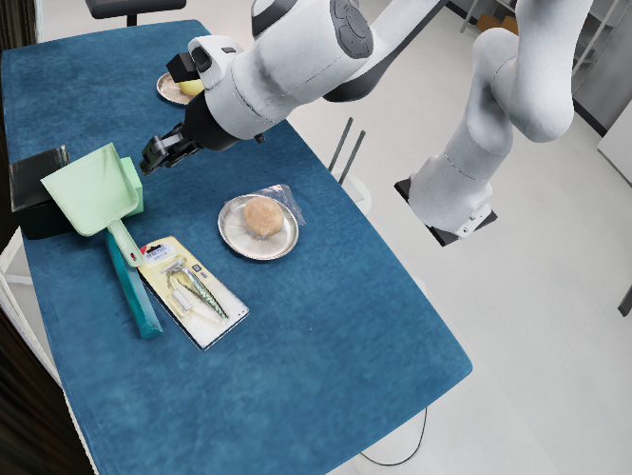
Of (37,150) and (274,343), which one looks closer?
(274,343)

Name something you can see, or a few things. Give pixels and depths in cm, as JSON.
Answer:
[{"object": "teal trough", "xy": [144, 320], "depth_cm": 51.7}, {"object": "wrapped bun", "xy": [260, 208], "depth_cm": 70.4}, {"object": "packaged razor", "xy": [195, 299], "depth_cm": 61.0}, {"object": "light green dustpan", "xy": [89, 185], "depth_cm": 57.1}]

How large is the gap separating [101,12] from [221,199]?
4.251 feet

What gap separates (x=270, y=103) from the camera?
414mm

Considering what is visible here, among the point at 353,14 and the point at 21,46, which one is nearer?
the point at 353,14

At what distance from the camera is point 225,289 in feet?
2.09

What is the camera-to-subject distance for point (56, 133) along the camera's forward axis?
2.379 feet

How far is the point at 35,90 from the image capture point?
77.8cm

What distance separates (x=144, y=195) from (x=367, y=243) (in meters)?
0.41

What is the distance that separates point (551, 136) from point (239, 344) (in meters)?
0.56

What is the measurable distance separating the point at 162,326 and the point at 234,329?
0.341 ft

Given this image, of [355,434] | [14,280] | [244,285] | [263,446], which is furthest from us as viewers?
[14,280]

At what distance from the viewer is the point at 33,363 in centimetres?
73.9

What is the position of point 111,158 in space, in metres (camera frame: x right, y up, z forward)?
(-0.312, 0.119, 0.596)

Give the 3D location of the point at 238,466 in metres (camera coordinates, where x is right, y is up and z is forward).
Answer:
(-0.095, -0.297, 0.493)

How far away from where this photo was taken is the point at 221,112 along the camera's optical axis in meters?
0.43

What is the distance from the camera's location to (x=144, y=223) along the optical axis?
671mm

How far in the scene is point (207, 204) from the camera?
0.73 m
